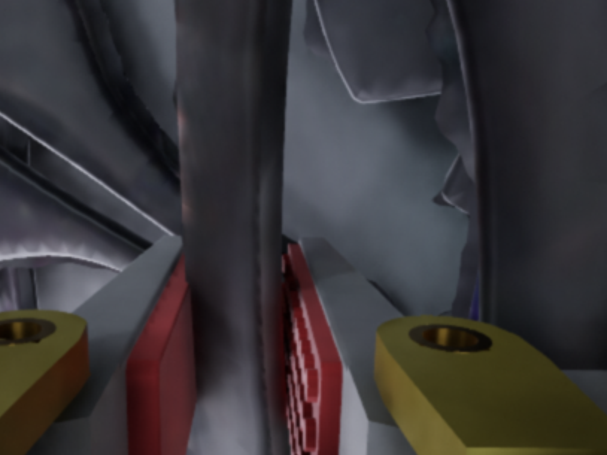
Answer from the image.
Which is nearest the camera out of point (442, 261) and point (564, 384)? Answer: point (564, 384)
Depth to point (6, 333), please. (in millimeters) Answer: 46 millimetres
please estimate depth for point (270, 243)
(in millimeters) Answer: 72 millimetres
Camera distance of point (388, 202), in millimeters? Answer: 212 millimetres
